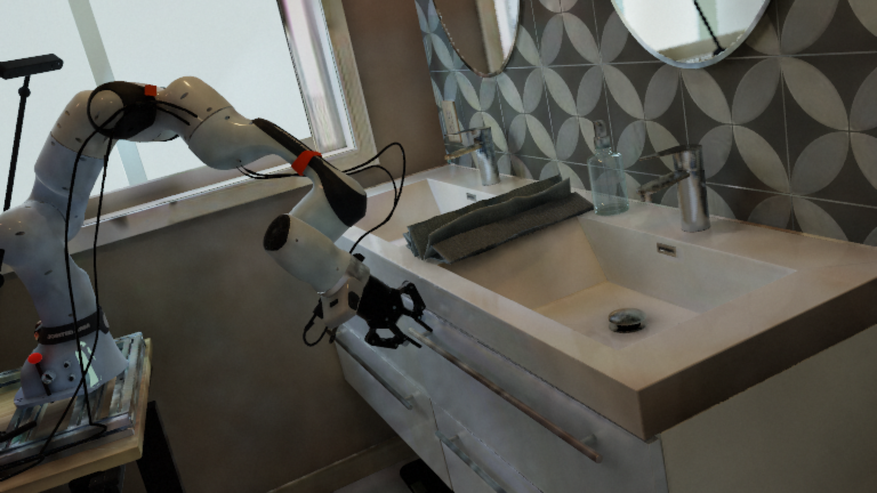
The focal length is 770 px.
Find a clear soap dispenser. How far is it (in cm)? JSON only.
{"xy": [611, 172], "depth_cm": 153.3}
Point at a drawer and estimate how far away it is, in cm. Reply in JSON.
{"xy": [397, 392], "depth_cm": 187.7}
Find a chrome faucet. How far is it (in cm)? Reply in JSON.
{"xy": [691, 153], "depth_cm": 133.1}
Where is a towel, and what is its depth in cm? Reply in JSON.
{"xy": [501, 215], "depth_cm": 157.8}
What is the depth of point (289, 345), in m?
2.299
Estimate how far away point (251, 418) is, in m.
2.290
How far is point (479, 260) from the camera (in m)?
1.526
